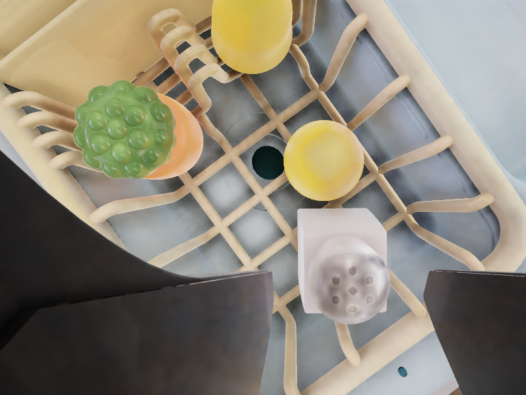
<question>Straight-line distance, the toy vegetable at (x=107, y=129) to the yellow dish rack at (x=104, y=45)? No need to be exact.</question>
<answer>About 5 centimeters, straight-line.</answer>
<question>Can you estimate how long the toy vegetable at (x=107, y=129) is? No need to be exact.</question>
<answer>Approximately 4 centimeters.</answer>
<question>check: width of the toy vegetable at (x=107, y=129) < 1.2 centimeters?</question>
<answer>no</answer>
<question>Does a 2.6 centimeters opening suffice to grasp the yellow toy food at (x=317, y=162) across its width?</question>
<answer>no</answer>
